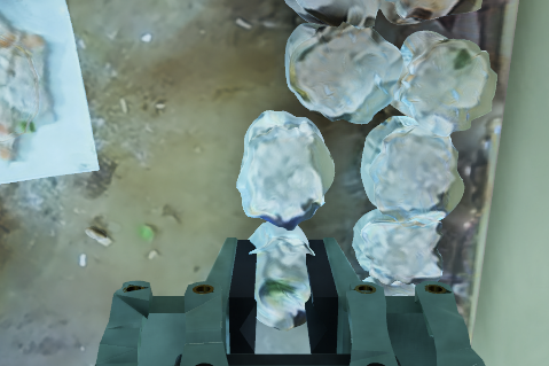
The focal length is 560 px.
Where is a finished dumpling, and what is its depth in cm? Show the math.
Pixel: (348, 82)
Edges: (285, 60), (395, 83)
Size in pixels = sqrt((395 - 285)^2 + (83 - 60)^2) = 112 px
True size ≈ 3.9 cm
Depth = focal length * true size / size in pixels = 560 * 3.9 / 112 = 19.5 cm
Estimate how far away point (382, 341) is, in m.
0.13
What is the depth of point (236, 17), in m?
0.20
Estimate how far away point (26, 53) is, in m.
0.20
